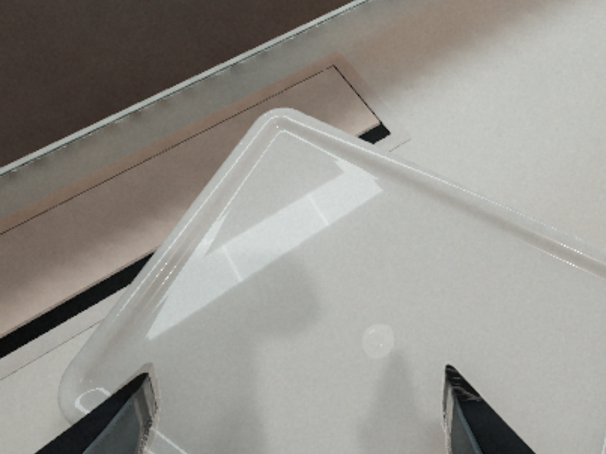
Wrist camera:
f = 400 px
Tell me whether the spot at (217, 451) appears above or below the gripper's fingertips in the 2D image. below
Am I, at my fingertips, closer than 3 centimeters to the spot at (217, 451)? no
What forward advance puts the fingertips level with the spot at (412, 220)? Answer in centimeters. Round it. 6 centimeters
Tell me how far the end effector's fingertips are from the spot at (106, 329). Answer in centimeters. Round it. 7 centimeters
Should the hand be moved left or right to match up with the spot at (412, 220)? right
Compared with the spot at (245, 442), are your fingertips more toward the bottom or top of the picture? top
